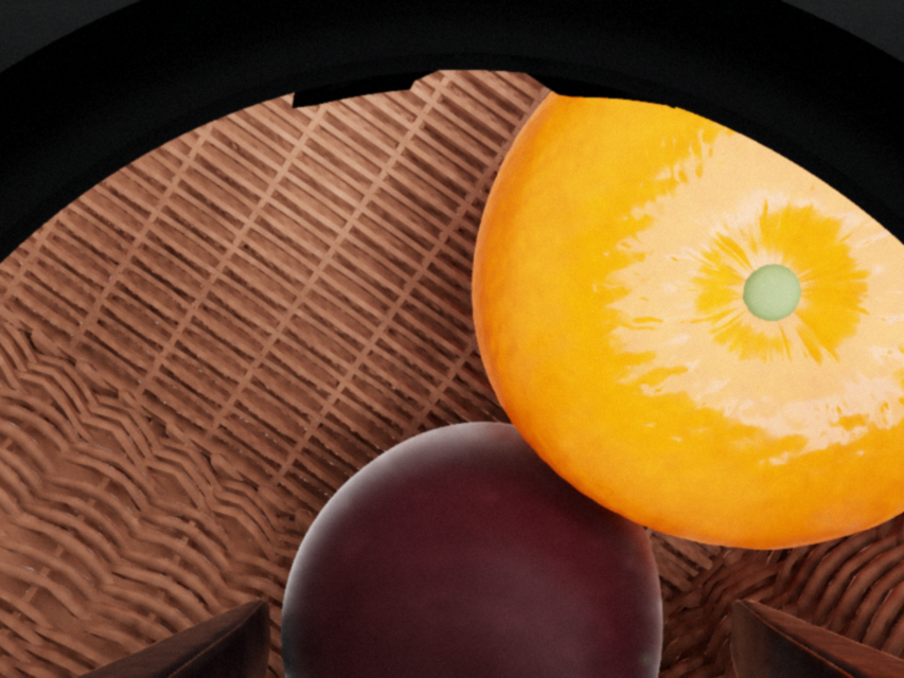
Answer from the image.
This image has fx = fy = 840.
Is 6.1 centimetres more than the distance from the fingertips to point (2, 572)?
Nope.
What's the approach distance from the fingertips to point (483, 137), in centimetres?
About 4.5 centimetres.
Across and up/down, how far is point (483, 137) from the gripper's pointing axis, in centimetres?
Left by 0.2 centimetres, then up by 8.1 centimetres.
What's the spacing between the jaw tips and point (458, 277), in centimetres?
About 6.9 centimetres.
